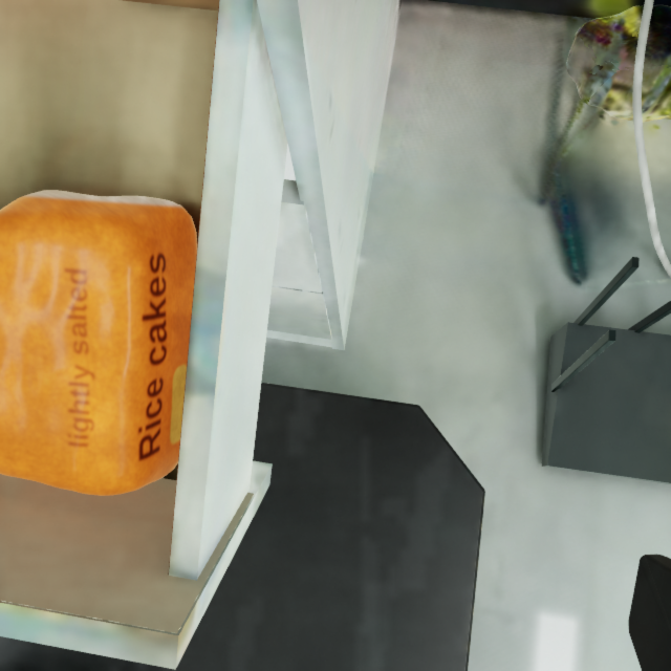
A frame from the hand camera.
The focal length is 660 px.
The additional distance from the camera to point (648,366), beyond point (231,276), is 464 mm.
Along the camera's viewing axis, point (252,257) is 312 mm out.
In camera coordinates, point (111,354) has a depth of 312 mm.
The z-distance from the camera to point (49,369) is 313 mm.
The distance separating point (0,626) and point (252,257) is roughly 187 mm.
